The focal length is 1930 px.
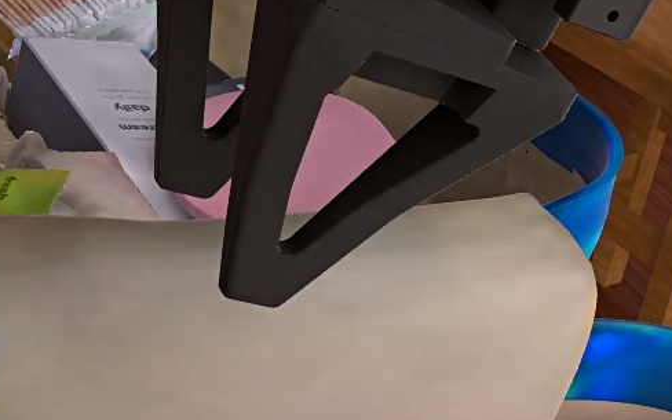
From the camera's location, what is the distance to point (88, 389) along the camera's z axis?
44.5 cm

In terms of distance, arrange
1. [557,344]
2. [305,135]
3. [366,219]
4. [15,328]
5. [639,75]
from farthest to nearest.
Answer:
[639,75] > [557,344] > [15,328] > [366,219] > [305,135]

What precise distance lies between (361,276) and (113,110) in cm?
22.3

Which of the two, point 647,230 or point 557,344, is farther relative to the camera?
point 647,230

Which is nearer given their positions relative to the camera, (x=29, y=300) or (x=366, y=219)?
(x=366, y=219)

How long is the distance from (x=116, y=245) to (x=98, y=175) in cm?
17.8

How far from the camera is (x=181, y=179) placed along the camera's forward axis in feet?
1.43

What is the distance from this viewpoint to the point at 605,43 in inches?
76.71

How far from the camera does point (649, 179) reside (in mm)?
2313

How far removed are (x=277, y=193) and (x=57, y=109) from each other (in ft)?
1.07

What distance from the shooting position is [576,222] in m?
0.56

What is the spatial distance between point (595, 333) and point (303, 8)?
207 mm

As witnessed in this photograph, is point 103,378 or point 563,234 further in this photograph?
point 563,234

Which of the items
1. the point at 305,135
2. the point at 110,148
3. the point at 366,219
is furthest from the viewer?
the point at 110,148

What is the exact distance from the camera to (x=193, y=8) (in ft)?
1.36

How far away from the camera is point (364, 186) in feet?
1.30

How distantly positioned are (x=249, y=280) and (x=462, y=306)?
11.1 cm

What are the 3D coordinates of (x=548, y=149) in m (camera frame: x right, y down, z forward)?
(0.070, -0.020, 0.638)

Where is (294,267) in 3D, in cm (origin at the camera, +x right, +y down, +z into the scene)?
(-0.9, 1.2, 40.1)

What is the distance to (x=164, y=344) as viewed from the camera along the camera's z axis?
17.95 inches

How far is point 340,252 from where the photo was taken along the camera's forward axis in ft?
1.32

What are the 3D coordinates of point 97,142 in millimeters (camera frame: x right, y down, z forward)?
(-83, -23, 669)

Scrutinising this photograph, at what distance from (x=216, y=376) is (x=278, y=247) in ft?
0.23
